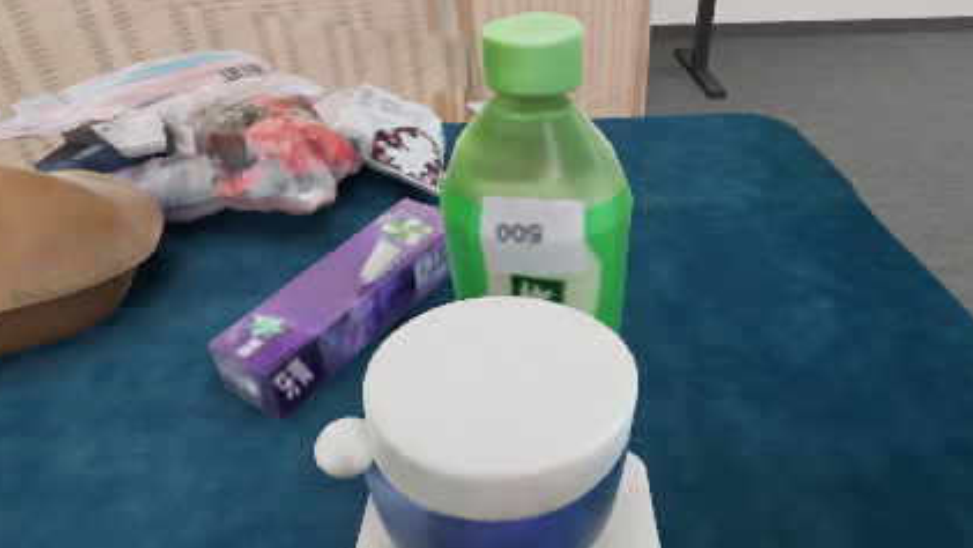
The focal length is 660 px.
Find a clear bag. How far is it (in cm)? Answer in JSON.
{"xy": [273, 163], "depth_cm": 45.9}
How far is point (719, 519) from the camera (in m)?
0.307
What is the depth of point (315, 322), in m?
0.373
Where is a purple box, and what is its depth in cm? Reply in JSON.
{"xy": [294, 352], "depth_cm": 35.2}
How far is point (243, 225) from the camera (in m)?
0.529
